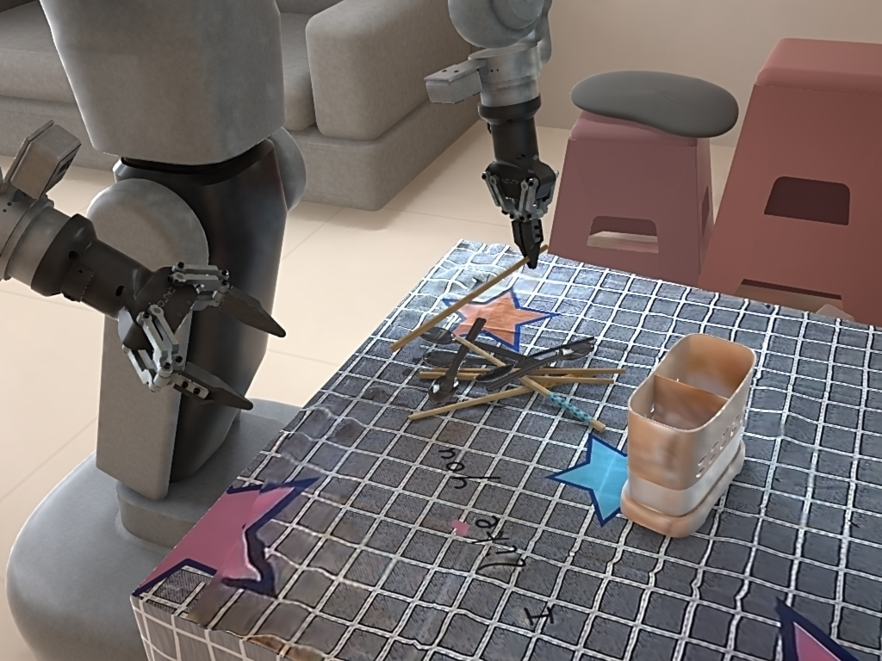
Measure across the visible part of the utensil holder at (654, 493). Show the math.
True size ≈ 21.5 cm
Edge pixels: (673, 537), (697, 333)
Apparent size = √((697 - 673)² + (537 - 333)²) = 205 px
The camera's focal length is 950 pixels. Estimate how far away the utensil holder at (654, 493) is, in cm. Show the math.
Depth = focal length · true size / apparent size = 950 · 21.5 / 205 = 99.6 cm
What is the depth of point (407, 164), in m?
2.85
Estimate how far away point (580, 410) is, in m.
1.10
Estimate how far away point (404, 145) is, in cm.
280.7
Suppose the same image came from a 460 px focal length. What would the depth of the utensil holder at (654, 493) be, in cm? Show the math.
Depth = focal length · true size / apparent size = 460 · 21.5 / 205 = 48.2 cm
